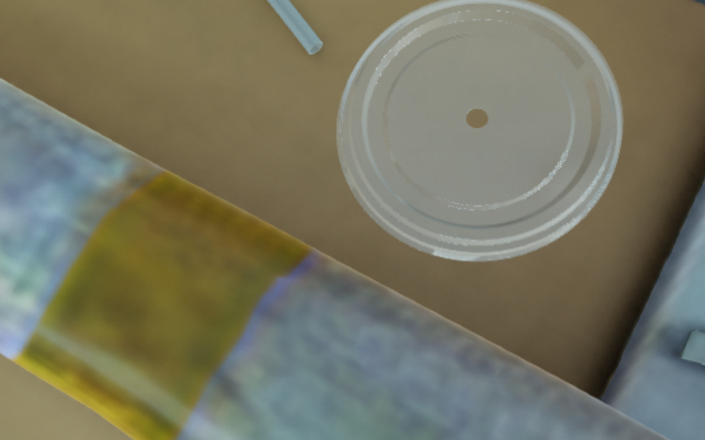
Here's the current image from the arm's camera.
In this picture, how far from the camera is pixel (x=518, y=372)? 14.6 centimetres
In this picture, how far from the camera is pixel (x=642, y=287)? 21.9 centimetres
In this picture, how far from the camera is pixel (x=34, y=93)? 24.5 centimetres
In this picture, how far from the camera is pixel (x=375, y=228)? 22.7 centimetres
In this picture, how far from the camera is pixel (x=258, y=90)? 24.0 centimetres
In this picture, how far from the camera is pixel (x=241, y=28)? 24.6 centimetres
